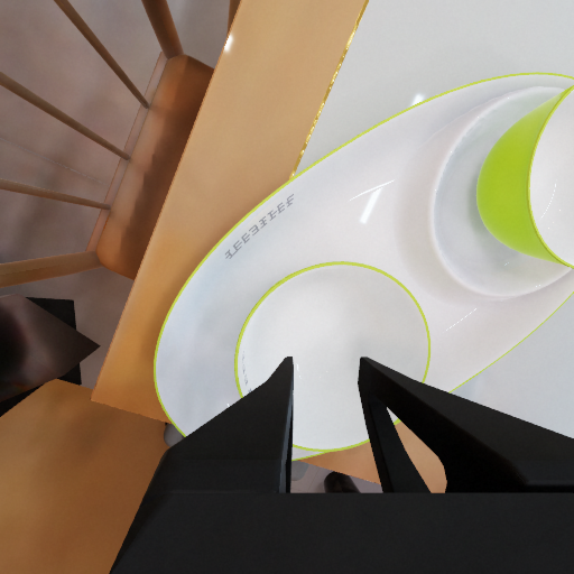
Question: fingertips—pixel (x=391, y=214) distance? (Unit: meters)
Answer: 0.147 metres.

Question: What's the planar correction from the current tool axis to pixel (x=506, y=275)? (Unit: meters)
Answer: Right 0.160 metres and up 0.004 metres.

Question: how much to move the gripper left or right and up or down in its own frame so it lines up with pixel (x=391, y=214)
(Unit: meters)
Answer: Right 0.063 metres and up 0.051 metres.

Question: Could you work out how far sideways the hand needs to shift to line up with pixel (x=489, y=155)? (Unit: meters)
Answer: Right 0.121 metres.

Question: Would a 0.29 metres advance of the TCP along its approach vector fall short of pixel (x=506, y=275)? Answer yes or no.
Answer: No.

